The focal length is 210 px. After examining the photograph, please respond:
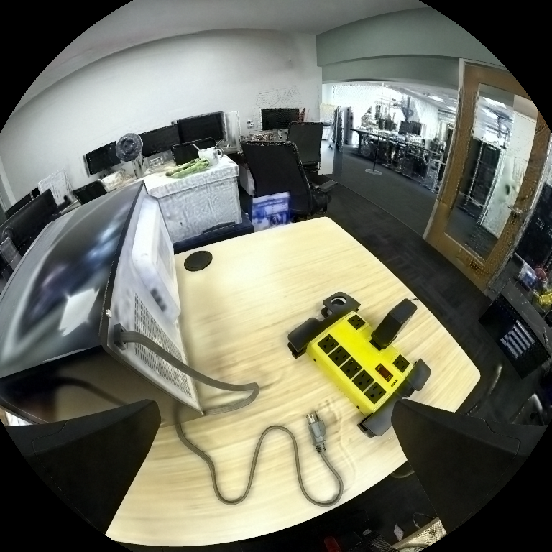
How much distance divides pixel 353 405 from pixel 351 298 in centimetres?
20.8

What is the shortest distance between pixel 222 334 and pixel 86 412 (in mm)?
288

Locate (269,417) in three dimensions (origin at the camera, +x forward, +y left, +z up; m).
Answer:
(0.288, 0.010, -0.223)

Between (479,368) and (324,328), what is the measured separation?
164.5 cm

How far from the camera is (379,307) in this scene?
435 millimetres

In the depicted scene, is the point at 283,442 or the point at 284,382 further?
the point at 284,382

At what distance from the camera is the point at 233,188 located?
73.7 cm

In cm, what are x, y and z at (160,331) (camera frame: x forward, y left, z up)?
(25.2, 15.4, -7.5)

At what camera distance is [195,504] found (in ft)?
0.559

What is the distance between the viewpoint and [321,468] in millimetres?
221

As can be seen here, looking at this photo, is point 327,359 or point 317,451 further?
point 327,359

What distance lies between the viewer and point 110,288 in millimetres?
147

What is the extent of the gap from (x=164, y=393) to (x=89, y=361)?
0.094 m

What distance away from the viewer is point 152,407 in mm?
57

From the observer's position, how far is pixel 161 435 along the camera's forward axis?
251 mm

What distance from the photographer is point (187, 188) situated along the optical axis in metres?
0.658

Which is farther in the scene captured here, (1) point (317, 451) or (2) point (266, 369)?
(2) point (266, 369)
